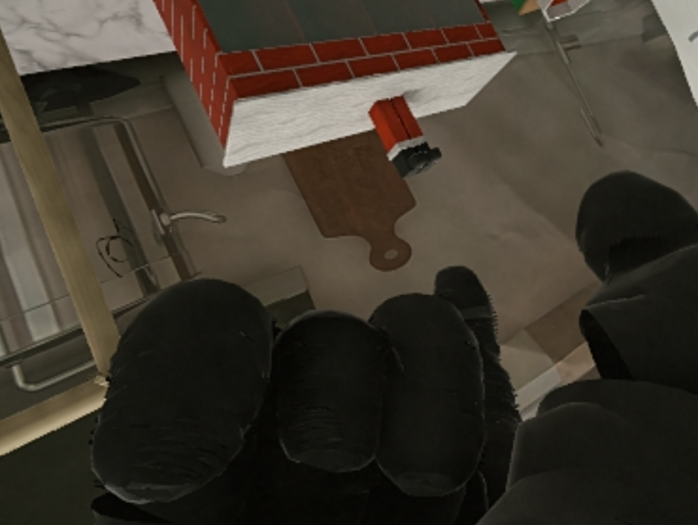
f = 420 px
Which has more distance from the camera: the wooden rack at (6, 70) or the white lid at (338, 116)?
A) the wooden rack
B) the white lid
B)
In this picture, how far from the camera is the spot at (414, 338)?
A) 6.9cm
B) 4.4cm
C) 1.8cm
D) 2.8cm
A)
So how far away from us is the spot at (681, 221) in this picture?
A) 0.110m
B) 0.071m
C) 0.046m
B)
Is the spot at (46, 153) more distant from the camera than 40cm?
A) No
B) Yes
A)
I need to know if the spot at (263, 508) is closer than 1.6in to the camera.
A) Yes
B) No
B)
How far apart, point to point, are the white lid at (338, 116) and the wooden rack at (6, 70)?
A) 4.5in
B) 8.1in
B)
